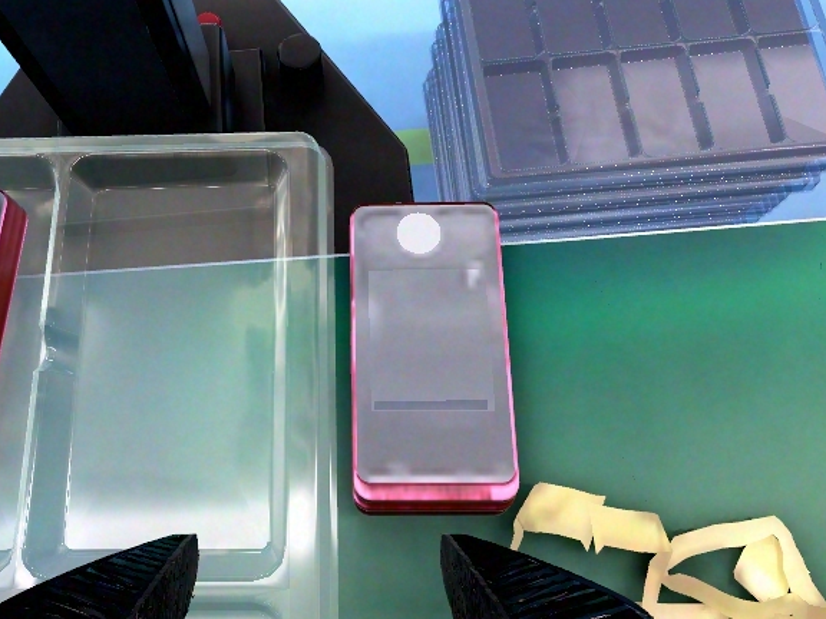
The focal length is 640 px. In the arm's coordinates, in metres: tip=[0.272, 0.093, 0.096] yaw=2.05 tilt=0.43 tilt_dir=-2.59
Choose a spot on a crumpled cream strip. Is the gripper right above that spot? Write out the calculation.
Crumpled cream strip: pixel (806, 592)
Spot straight below the gripper: (324, 530)
Error right in the picture ≈ 0.152 m
Error up in the picture ≈ -0.019 m
Picture right, in the arm's axes = (cos(yaw), sin(yaw)) = (cos(2.05), sin(2.05)) = (-0.461, 0.887)
Picture up, in the arm's axes = (-sin(yaw), cos(yaw)) = (-0.887, -0.461)
Move = error right * picture right + error up * picture up = 0.152 * (-0.461, 0.887) + (-0.019) * (-0.887, -0.461) = (-0.053, 0.144) m
Goal = tip + move = (0.272, 0.093) + (-0.053, 0.144) = (0.219, 0.237) m
Distance to move = sqrt((-0.053)^2 + 0.144^2) = 0.153 m
Lined up (within 0.02 m)? 0.153 >= 0.02, so no
